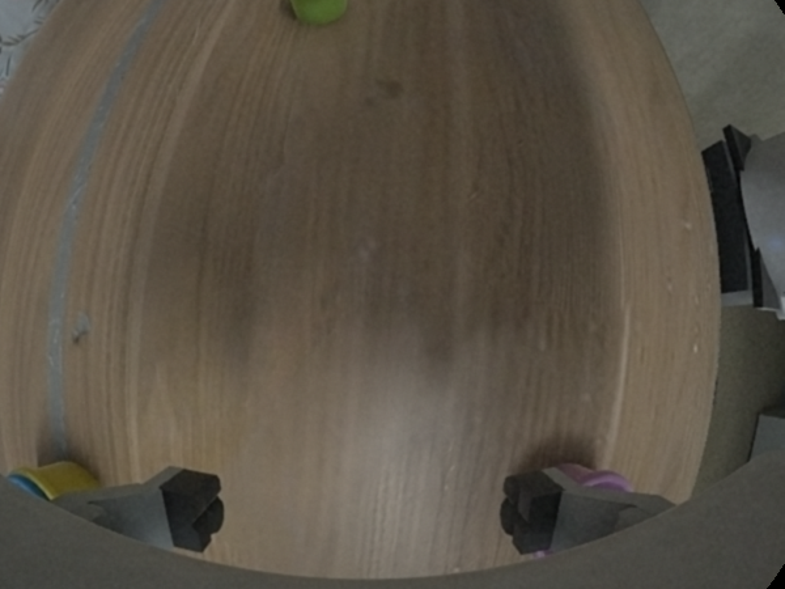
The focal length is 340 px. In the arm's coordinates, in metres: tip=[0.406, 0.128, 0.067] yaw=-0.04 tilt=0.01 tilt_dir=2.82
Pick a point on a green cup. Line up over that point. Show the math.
Green cup: pixel (318, 3)
Going straight down, the gripper lands at: (365, 428)
Offset right in the picture ≈ -0.030 m
Offset up in the picture ≈ 0.240 m
Picture right, in the arm's axes = (cos(yaw), sin(yaw)) = (cos(-0.04), sin(-0.04)) = (0.999, -0.040)
Picture up, in the arm's axes = (-sin(yaw), cos(yaw)) = (0.040, 0.999)
Move = offset right × picture right + offset up × picture up = -0.030 × (0.999, -0.040) + 0.240 × (0.040, 0.999) = (-0.020, 0.241) m
New position = tip + move = (0.406, 0.128) + (-0.020, 0.241) = (0.386, 0.369) m
Length of the move = √((-0.020)² + 0.241²) = 0.242 m
Lined up before the move (within 0.02 m)? 0.242 ≥ 0.02, so no
